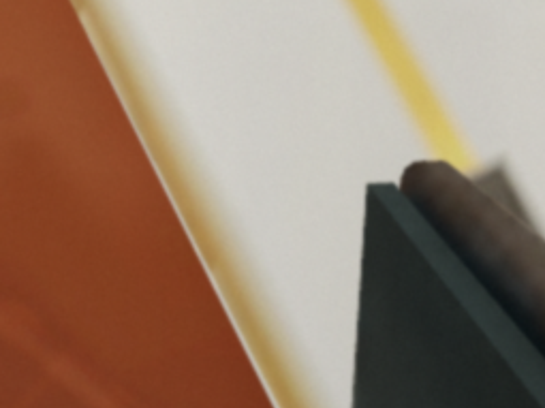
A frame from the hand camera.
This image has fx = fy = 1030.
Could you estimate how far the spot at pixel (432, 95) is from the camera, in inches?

roughly 4.4 inches

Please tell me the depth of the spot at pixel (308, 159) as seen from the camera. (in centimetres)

roughly 11.1 centimetres

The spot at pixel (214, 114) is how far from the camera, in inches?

roughly 4.4 inches

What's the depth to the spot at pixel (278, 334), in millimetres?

roughly 111 millimetres

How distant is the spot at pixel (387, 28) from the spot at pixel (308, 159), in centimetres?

roughly 1.6 centimetres

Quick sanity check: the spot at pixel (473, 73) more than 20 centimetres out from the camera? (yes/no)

no

